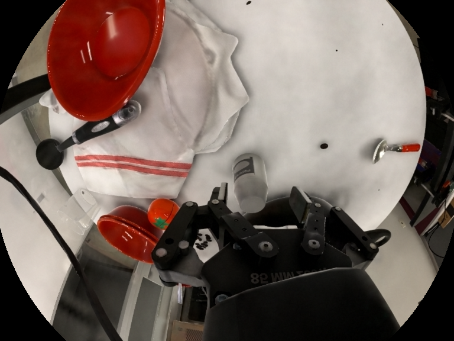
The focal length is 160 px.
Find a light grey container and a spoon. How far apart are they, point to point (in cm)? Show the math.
Light grey container: at (255, 189), depth ≈ 16.0 cm
Spoon: at (383, 145), depth ≈ 17.8 cm
Offset across the image ≈ 24.4 cm
Depth offset = 17.8 - 16.0 = 1.8 cm
Straight-line distance = √(offset across the image² + depth offset²) = √(24.4² + 1.8²) = 24.5 cm
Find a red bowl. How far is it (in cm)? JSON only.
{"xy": [85, 85], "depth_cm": 12.0}
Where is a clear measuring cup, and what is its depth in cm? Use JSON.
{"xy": [78, 210], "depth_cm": 23.4}
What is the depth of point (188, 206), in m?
0.110
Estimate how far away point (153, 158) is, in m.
0.209
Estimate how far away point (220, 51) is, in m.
0.129
